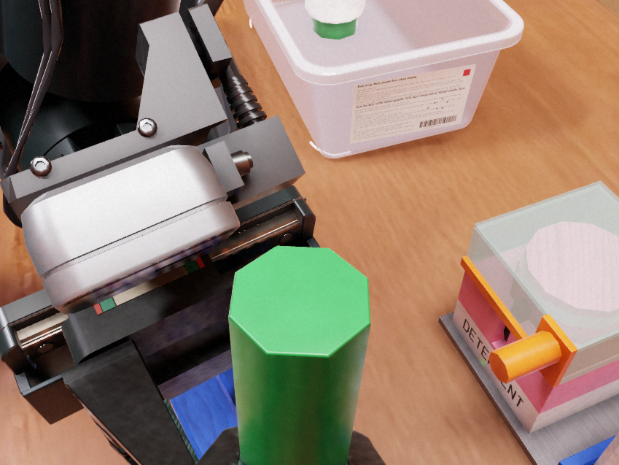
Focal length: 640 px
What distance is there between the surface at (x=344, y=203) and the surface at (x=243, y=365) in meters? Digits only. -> 0.443
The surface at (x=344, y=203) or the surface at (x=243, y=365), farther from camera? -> surface at (x=344, y=203)
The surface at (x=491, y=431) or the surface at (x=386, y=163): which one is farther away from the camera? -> surface at (x=386, y=163)
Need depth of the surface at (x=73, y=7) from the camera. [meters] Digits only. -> 0.181
